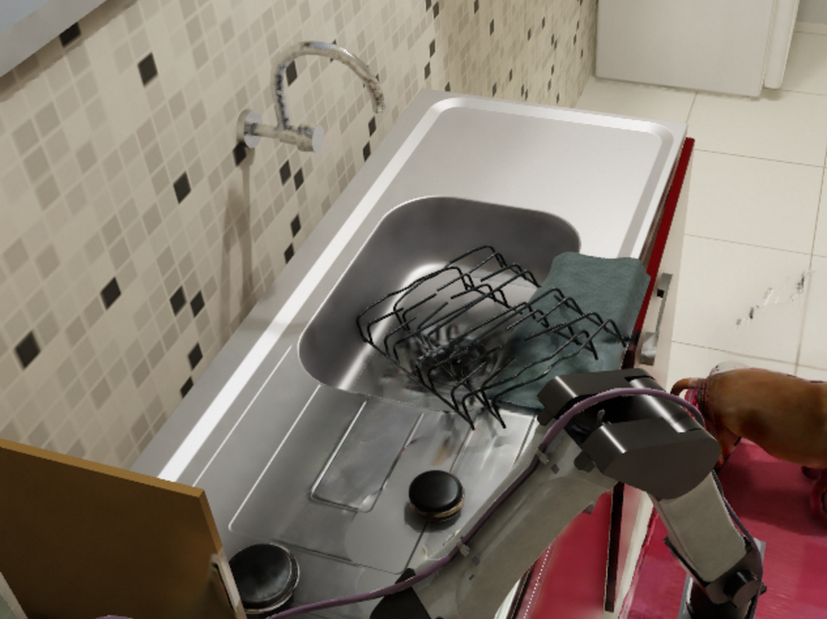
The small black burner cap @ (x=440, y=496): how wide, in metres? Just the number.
0.06
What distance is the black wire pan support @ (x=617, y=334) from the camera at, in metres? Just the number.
1.34
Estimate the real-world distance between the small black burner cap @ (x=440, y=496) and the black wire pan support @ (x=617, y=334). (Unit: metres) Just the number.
0.33
